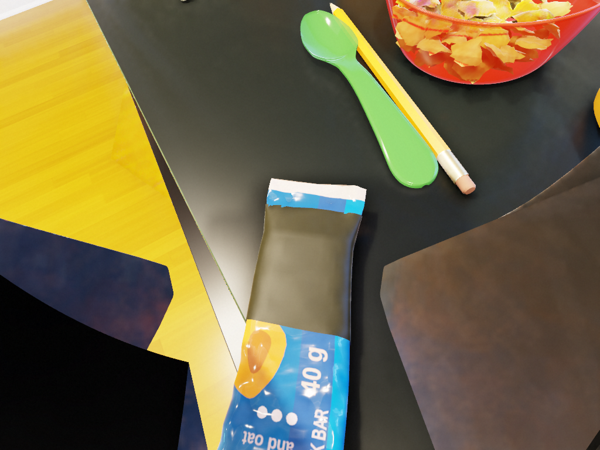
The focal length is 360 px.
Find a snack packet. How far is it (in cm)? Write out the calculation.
Location: (313, 372)
Opposite edges: (246, 314), (350, 323)
Apparent size = sqrt((350 - 246)^2 + (323 - 314)^2) = 104 px
Actual size ≈ 4.0 cm
Distance from the camera = focal length * actual size / apparent size = 360 * 4.0 / 104 = 13.8 cm
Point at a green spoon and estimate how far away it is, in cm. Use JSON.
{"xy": [401, 157], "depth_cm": 18.1}
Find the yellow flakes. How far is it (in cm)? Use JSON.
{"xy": [486, 11], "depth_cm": 20.3}
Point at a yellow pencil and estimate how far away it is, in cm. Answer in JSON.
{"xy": [430, 139], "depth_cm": 18.5}
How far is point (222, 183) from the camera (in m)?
0.195
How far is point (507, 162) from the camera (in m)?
0.180
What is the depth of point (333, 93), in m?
0.221
